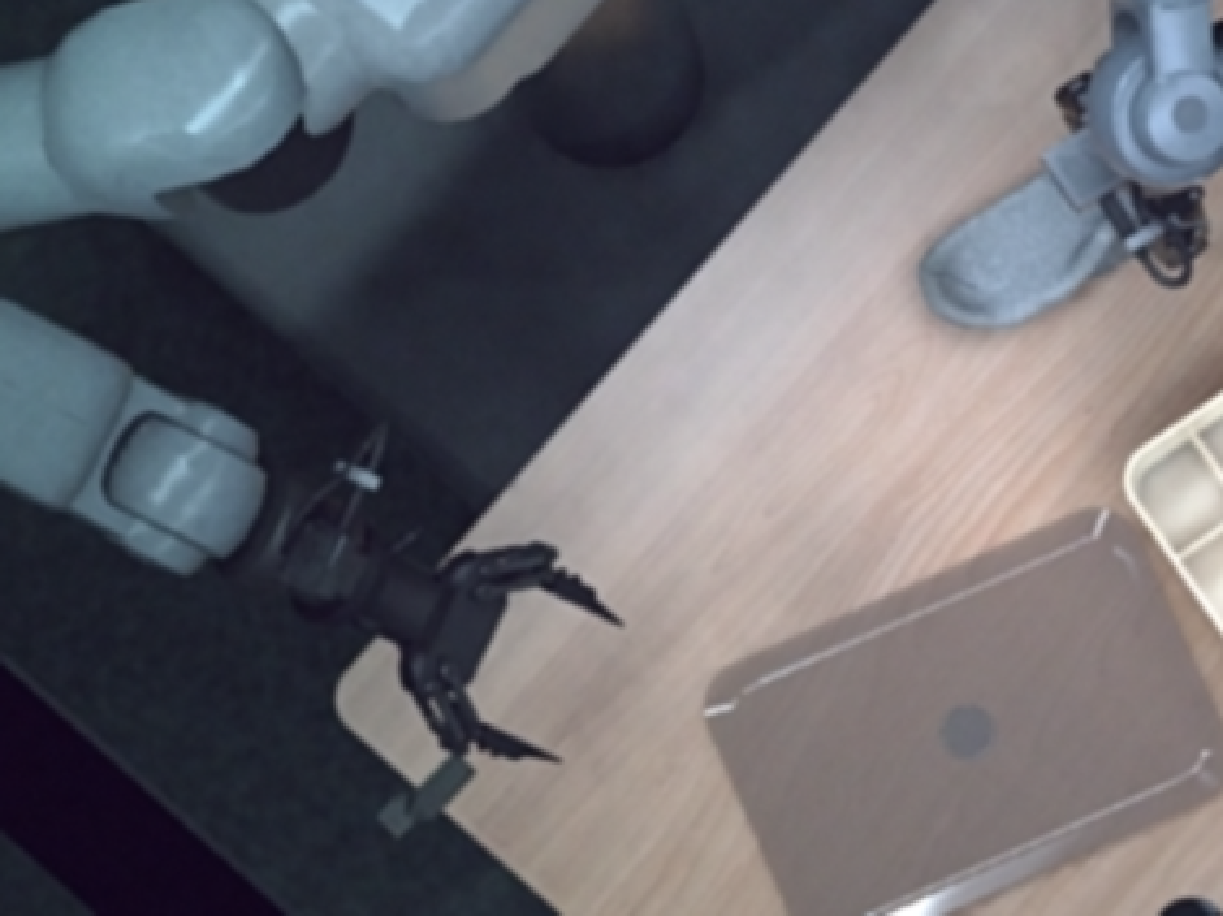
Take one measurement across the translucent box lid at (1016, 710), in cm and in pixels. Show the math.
Actual span ≈ 29.7 cm
Endpoints: (752, 827), (1183, 637)
Span in pixels = √((1183 − 752)² + (827 − 637)²) = 471 px
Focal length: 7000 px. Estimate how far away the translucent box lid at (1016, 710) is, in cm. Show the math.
Distance from the camera = focal length × actual span ÷ span in pixels = 7000 × 29.7 ÷ 471 = 441.4 cm
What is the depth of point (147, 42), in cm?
372.8
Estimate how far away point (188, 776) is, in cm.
505.9
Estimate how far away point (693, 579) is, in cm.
442.4
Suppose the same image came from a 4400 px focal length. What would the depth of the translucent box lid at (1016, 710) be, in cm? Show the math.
Distance from the camera = focal length × actual span ÷ span in pixels = 4400 × 29.7 ÷ 471 = 277.5 cm
